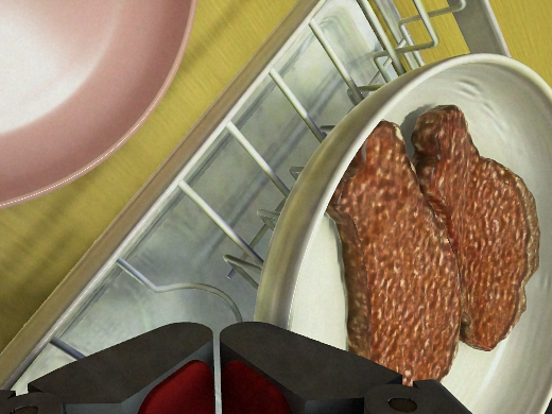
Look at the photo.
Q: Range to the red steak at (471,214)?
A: 24.2 cm
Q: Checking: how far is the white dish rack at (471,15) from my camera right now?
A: 25.6 cm
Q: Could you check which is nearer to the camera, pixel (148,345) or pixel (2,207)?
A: Pixel (148,345)
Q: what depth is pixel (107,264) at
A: 14.4 cm
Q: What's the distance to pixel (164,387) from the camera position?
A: 11.6 cm
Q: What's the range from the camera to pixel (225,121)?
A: 16.3 cm
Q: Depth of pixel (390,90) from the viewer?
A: 16.8 cm
